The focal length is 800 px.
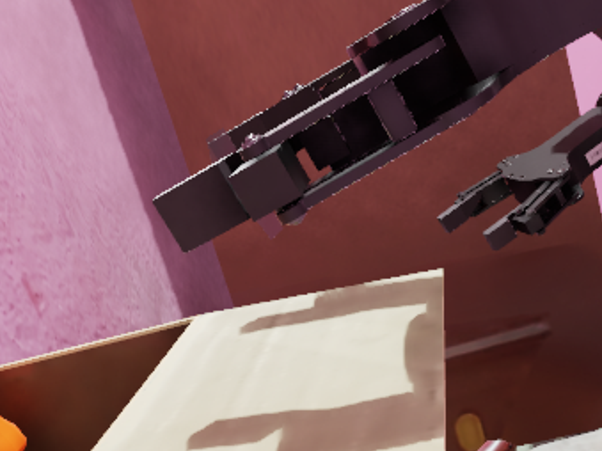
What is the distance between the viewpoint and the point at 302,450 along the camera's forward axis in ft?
0.549

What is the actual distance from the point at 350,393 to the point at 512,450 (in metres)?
0.390

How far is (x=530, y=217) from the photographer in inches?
21.77

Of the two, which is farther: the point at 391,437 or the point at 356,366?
the point at 356,366

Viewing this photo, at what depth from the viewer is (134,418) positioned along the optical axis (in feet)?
0.678

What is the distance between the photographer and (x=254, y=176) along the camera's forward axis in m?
0.170

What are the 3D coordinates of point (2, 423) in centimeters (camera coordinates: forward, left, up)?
(27.4, 10.2, -6.8)

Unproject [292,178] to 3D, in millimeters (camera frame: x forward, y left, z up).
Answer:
(170, 2, 10)

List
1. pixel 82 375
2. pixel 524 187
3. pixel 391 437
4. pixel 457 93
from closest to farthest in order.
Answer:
pixel 391 437
pixel 457 93
pixel 82 375
pixel 524 187

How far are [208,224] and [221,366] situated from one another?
5.5cm

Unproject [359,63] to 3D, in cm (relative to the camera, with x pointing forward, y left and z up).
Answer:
(19.5, -1.4, 3.9)

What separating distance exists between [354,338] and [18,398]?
0.469ft

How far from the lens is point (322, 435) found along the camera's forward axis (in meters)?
0.171

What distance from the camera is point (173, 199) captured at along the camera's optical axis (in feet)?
0.615

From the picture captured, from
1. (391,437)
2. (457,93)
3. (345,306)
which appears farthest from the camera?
(345,306)

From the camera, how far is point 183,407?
20.5 cm

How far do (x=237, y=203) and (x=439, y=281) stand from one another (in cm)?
8.8

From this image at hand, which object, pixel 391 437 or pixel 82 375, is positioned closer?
pixel 391 437

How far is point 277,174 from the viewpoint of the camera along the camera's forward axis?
6.68 inches

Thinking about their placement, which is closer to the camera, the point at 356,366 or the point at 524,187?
the point at 356,366

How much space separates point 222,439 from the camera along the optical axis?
18.2 centimetres

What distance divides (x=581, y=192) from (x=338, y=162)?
43.7 centimetres

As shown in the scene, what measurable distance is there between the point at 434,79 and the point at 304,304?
0.320 feet
